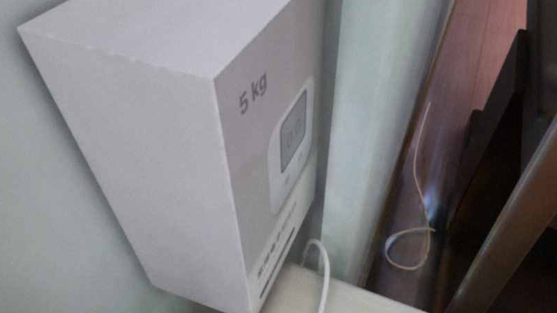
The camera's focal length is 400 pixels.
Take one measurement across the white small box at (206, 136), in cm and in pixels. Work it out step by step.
Real span ≈ 12.6 cm
Opposite edges: (103, 191), (322, 75)
Span in pixels = sqrt((322 - 103)^2 + (191 - 75)^2) = 248 px
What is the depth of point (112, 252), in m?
0.221
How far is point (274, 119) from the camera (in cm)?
17.8
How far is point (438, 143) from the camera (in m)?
1.042
